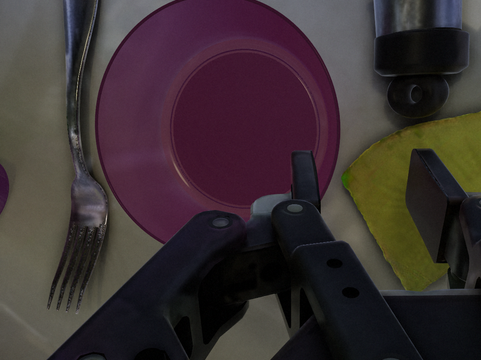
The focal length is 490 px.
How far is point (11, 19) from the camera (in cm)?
29.9
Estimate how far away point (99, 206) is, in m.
0.299
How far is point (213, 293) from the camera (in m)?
0.122
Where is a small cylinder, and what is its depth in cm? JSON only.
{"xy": [433, 30], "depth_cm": 20.7}
